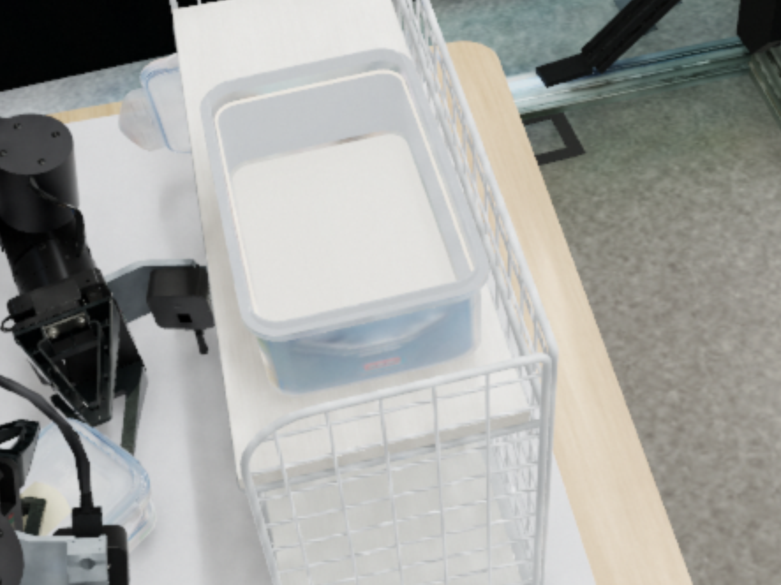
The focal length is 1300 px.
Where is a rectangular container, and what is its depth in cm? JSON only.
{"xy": [319, 247], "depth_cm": 73.1}
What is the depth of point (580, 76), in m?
1.933
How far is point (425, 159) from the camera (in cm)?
72.5
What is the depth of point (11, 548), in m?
0.620
